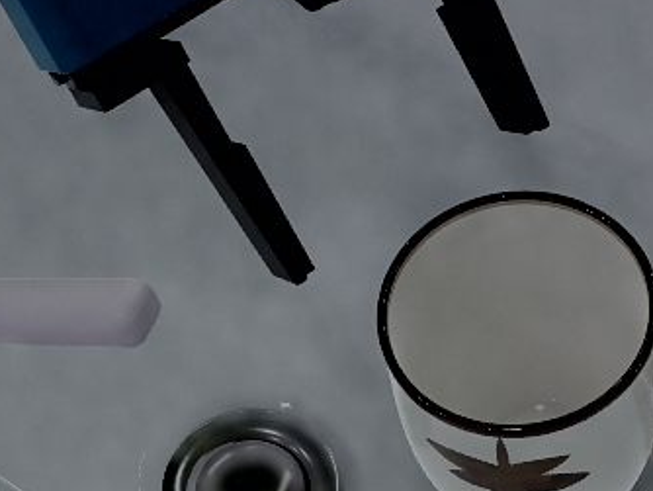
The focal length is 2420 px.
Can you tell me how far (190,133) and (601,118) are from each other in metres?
0.181

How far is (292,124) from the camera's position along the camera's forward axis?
809mm

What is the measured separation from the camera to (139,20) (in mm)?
637

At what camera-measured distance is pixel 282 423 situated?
2.496ft

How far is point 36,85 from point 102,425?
0.414ft

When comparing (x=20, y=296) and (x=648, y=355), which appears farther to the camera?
(x=648, y=355)

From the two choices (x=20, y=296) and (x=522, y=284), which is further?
(x=522, y=284)

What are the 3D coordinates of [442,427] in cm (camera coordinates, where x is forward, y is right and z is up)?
(65.4, 3.2, -4.9)

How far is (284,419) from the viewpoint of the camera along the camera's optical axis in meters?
0.761

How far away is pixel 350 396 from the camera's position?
764mm

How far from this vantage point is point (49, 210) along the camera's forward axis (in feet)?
2.590

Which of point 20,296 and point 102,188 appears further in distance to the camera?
point 102,188

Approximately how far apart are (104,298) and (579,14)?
1.340ft

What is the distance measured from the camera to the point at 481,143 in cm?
80.3

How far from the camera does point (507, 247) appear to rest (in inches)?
27.61

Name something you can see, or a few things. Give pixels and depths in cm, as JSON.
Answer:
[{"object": "white cup", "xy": [562, 392], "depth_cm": 74.4}, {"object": "tap lever", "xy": [120, 312], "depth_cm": 39.3}]

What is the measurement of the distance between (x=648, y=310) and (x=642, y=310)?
0.071ft

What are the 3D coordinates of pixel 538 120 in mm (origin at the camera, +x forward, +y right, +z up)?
(686, 60, 35)
